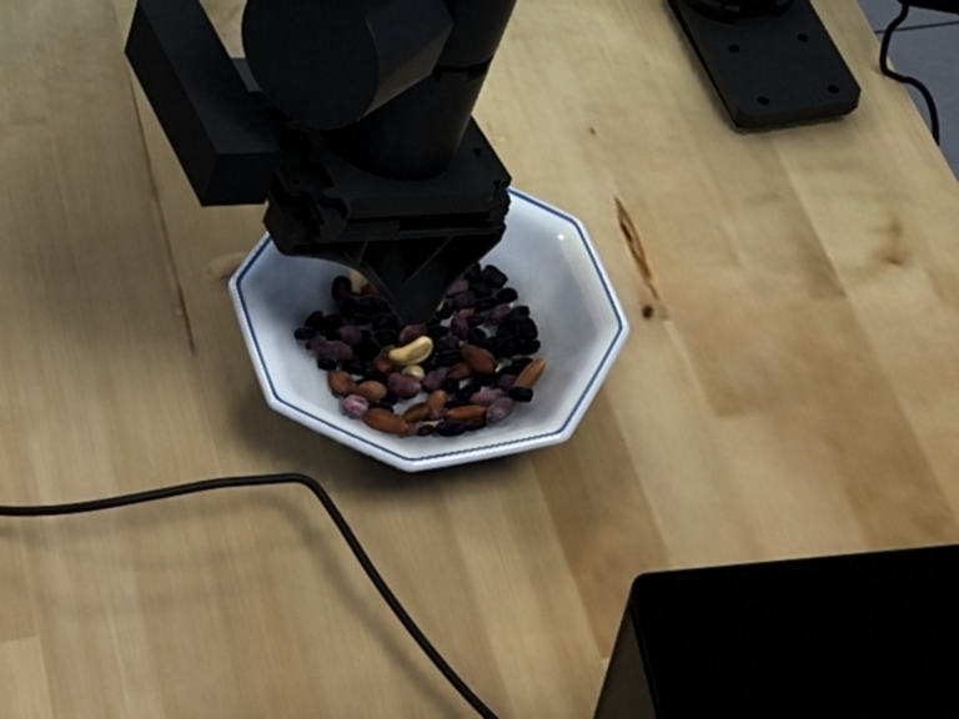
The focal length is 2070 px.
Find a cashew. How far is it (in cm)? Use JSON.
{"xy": [421, 348], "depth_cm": 93.3}
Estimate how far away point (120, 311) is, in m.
0.957
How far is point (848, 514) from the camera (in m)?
0.926
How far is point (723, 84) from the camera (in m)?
1.072
